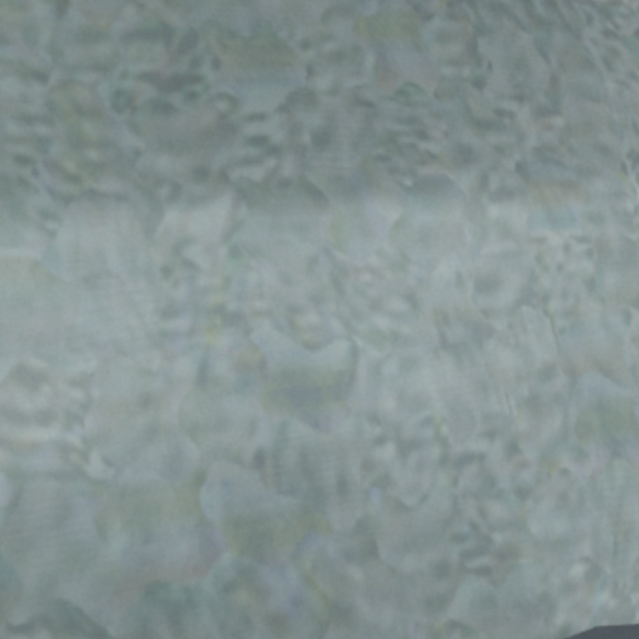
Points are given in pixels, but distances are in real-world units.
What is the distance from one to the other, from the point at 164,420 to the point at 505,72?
0.462 meters

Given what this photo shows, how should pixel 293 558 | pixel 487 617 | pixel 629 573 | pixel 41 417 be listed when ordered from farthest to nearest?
pixel 629 573
pixel 487 617
pixel 293 558
pixel 41 417

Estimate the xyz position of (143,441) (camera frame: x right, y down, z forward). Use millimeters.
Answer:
(-118, 81, 796)

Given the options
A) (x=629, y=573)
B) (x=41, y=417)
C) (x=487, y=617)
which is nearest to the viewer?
(x=41, y=417)

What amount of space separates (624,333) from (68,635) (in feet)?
1.778

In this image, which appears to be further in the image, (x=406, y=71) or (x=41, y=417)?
(x=406, y=71)

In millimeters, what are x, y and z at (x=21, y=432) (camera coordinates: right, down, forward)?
(-189, 71, 760)

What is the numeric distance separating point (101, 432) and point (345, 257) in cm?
23.8

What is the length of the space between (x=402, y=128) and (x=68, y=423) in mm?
376

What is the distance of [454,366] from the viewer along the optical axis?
3.050ft

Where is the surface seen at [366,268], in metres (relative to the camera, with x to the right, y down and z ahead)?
(0.037, -0.040, 0.914)

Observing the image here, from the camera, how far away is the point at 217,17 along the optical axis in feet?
2.978

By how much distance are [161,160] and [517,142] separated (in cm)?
33.9

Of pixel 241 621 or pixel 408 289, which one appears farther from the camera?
pixel 408 289

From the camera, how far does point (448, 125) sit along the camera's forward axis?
99.0 centimetres

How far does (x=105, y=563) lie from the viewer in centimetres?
76.4

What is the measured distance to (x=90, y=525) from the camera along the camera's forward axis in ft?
2.513

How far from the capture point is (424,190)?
96.0 cm

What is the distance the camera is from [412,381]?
35.73 inches

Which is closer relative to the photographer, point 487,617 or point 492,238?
point 487,617

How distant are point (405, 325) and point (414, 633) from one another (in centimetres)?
23.1

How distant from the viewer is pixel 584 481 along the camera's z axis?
961mm

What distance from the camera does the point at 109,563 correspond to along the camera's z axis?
0.765m
